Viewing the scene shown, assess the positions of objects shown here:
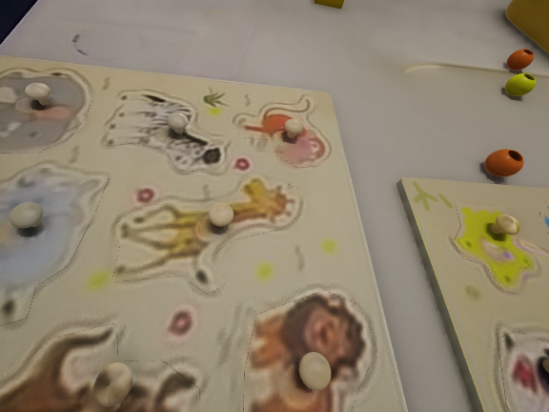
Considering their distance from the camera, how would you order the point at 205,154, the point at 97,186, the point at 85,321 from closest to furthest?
the point at 85,321, the point at 97,186, the point at 205,154

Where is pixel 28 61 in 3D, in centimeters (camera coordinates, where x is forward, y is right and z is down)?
(14.1, -16.0, -9.4)

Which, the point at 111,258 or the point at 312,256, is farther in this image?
the point at 312,256

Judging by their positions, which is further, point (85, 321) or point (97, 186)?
point (97, 186)

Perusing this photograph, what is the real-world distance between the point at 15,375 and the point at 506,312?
20.7 cm

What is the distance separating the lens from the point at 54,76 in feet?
0.459

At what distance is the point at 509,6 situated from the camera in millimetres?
340

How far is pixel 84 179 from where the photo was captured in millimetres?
113

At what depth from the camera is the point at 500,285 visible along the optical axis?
5.47 inches

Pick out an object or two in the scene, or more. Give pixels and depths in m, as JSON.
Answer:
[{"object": "sea animal puzzle board", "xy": [487, 305], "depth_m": 0.132}, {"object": "yellow bead", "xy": [515, 87], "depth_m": 0.242}]

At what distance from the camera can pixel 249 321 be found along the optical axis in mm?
101

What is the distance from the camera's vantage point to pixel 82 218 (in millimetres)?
104

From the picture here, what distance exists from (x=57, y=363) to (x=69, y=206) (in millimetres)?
65

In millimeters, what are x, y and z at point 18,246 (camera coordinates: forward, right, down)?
(93, -109, 17)

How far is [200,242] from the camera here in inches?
4.42

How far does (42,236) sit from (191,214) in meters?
0.064

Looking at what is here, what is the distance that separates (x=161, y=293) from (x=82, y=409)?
0.042 m

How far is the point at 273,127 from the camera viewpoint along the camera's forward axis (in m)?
0.159
